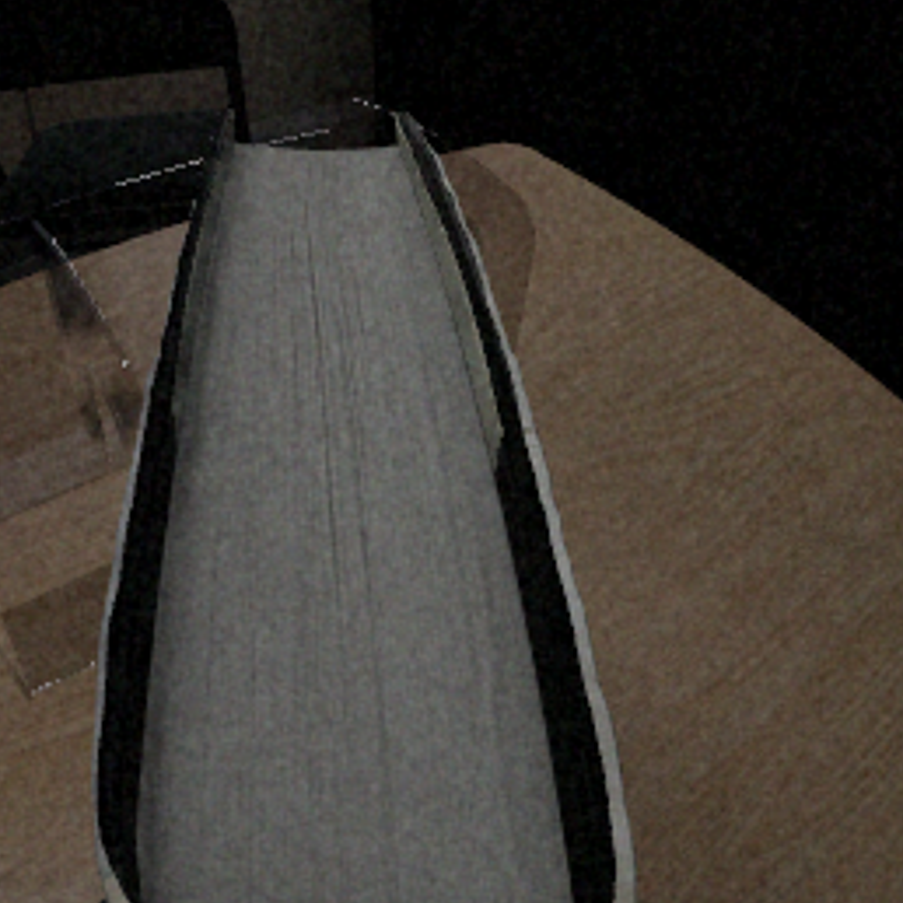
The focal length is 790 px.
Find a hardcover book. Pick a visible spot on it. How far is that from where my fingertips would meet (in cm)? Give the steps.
Where the fingertips would meet: at (337, 838), depth ~ 10.9 cm
Hardcover book: at (320, 526), depth ~ 7.7 cm
Forward = object depth - fingertip depth = 7.7 - 10.9 = -3.2 cm
Right of the fingertips ~ -0.2 cm
Down from the fingertips ~ -4.5 cm
Straight-line distance = sqrt(forward**2 + right**2 + down**2) = sqrt((-3.2)**2 + (-0.2)**2 + (-4.5)**2) = 5.5 cm
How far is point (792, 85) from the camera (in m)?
1.098
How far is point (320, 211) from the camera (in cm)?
12.2
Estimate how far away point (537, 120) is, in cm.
167.9
